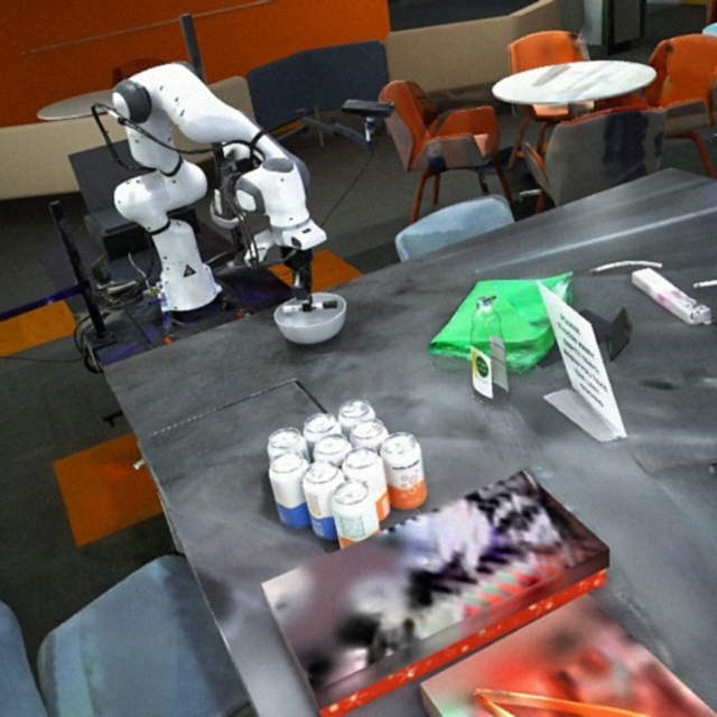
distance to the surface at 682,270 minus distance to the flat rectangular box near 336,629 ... 0.9 meters
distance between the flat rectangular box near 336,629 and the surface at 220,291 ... 1.6 meters
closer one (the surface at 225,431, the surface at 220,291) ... The surface at 225,431
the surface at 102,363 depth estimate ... 2.2 meters
